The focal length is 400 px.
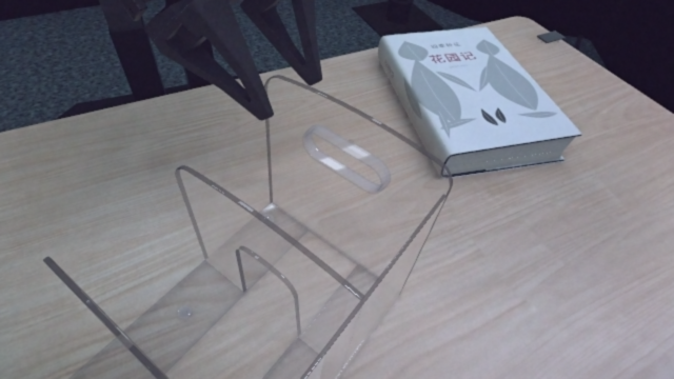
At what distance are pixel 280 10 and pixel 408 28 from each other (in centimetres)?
60.5

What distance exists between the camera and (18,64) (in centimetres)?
148.0

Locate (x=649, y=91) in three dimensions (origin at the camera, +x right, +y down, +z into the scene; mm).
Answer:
(1181, -372, 1513)

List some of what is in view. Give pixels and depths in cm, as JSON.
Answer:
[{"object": "white hardcover book", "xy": [488, 116], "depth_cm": 41.6}]

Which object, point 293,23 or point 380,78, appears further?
point 293,23

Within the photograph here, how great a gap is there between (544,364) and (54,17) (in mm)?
2132

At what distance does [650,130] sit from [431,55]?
280 mm

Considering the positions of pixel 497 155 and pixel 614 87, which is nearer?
pixel 497 155

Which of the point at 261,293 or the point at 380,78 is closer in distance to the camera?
the point at 261,293

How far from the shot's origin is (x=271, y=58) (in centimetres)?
163.0

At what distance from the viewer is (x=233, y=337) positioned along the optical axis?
29.1 centimetres

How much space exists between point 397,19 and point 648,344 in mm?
1798

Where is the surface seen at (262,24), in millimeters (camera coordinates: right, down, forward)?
(-53, -118, 287)

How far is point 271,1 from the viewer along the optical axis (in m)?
0.269

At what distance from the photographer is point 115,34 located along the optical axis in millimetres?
602

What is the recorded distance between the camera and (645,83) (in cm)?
154.2

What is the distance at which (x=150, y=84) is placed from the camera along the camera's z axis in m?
0.683

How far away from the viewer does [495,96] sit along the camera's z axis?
17.23 inches
